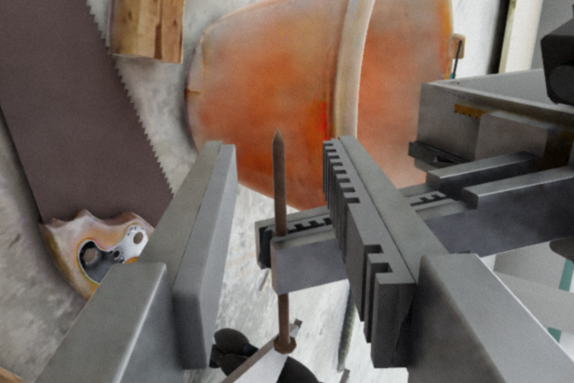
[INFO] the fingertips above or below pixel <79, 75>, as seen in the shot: below
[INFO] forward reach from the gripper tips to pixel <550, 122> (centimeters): 4.7
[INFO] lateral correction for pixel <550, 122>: right
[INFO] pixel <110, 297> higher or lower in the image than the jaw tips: lower
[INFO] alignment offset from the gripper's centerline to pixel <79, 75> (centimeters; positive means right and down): (-14.7, 1.5)
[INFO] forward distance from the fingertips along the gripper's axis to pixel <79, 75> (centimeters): 23.2
